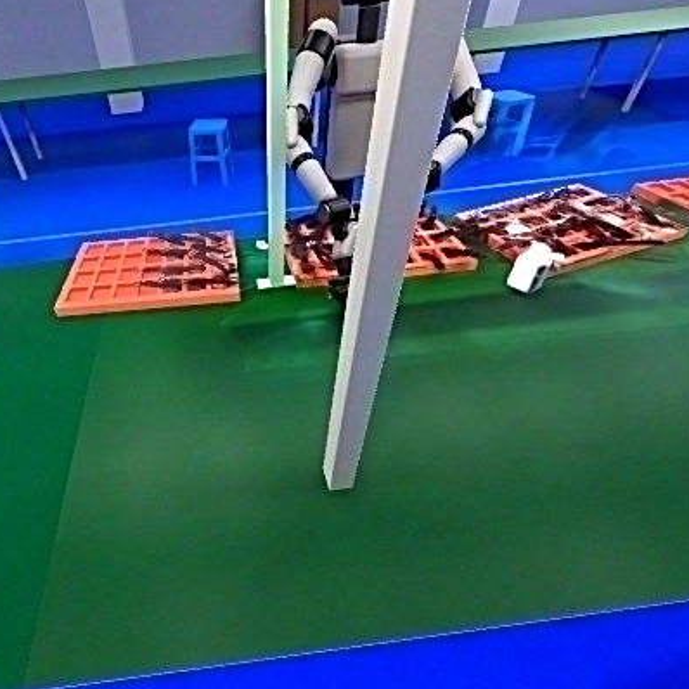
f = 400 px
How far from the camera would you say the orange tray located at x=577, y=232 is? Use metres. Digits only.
1.42
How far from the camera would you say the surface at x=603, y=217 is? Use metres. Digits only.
1.48
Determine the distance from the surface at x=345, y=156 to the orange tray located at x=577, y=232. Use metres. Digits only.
0.72
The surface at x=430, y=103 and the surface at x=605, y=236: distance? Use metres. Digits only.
1.23
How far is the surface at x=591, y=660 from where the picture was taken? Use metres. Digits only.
1.40
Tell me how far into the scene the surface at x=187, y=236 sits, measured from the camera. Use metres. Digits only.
1.17
